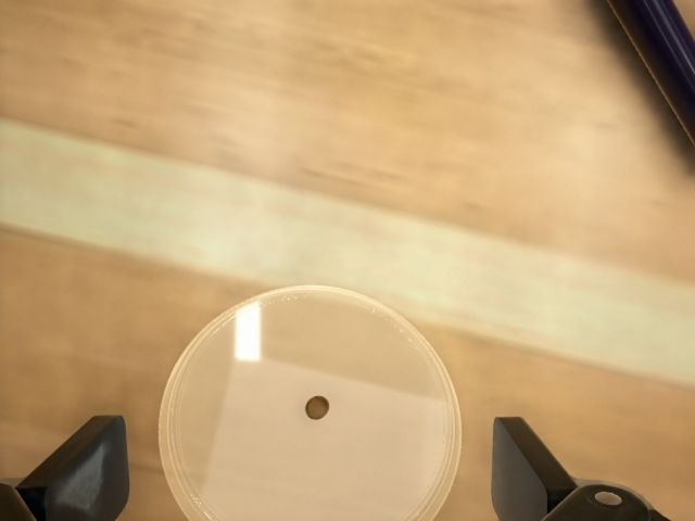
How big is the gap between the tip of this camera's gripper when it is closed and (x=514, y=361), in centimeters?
5.7

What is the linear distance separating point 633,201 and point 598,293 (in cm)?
2.5

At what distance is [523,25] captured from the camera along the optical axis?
15.6cm

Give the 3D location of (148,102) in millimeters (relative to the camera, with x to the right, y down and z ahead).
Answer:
(-51, -40, 158)

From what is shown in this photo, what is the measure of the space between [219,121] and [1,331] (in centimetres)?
8.1

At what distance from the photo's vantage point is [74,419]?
0.167m

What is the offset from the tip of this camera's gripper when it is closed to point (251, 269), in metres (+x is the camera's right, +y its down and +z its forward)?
(-0.016, -0.041, 0.006)

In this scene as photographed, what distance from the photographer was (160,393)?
0.166 meters

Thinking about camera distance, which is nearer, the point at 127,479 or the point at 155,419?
the point at 127,479

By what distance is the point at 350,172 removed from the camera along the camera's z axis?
0.160 metres

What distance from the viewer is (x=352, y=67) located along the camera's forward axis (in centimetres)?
15.7

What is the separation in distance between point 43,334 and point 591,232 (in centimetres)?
14.7

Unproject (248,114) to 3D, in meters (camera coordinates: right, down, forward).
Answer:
(-0.025, -0.037, 0.158)

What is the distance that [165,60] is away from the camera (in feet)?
0.514

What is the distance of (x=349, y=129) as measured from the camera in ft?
0.520

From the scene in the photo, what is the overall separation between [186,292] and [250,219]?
26 millimetres

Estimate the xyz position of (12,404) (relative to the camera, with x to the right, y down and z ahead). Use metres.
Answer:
(-0.090, 0.039, 0.166)

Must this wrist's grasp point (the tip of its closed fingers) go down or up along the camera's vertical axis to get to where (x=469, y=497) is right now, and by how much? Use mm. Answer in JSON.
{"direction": "down", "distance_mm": 21}

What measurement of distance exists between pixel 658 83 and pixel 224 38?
10.8 cm

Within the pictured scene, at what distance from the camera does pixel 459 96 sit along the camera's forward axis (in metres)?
0.158

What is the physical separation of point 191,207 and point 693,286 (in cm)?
13.3

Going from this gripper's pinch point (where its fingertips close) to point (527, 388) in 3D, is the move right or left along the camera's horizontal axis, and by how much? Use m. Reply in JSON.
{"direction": "right", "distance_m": 0.057}

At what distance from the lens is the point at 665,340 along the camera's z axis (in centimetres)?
16.4

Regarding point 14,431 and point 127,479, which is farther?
point 14,431
